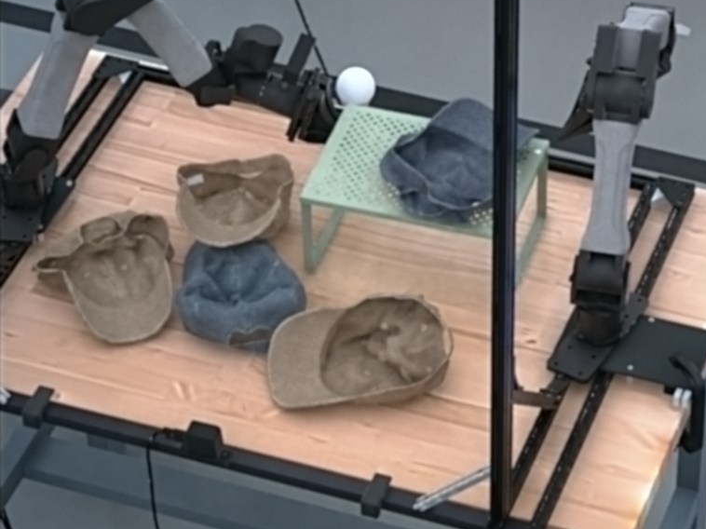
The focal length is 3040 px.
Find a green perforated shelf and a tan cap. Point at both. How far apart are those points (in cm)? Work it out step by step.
Green perforated shelf: pixel (326, 160), depth ≈ 454.9 cm
Tan cap: pixel (330, 360), depth ≈ 444.4 cm
Offset across the image ≈ 29.6 cm
Depth offset = 454.9 - 444.4 = 10.5 cm
Total distance = √(offset across the image² + depth offset²) = √(29.6² + 10.5²) = 31.4 cm
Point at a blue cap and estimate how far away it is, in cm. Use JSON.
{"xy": [436, 170], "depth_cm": 447.1}
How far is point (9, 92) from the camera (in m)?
5.49
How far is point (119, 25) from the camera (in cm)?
642.7
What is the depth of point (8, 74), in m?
6.30
